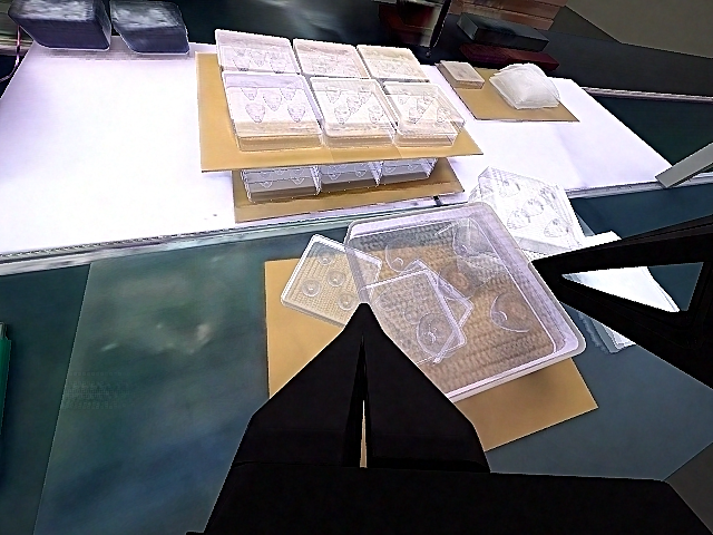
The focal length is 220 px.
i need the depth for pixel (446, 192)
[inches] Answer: About 15.6 inches.
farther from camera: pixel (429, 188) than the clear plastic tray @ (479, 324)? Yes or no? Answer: Yes.
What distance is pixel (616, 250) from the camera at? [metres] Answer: About 0.101 metres.
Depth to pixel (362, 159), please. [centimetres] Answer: About 29.3 centimetres.
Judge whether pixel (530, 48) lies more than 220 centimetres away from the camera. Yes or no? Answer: No.
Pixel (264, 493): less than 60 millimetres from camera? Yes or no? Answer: Yes.
